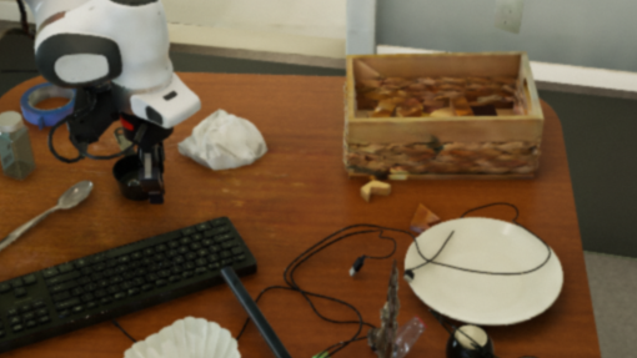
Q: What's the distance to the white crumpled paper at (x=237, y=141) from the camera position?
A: approximately 6.0 ft
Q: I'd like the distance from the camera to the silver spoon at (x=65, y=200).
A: approximately 5.8 ft
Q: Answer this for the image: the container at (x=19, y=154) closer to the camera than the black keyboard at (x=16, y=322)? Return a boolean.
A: false
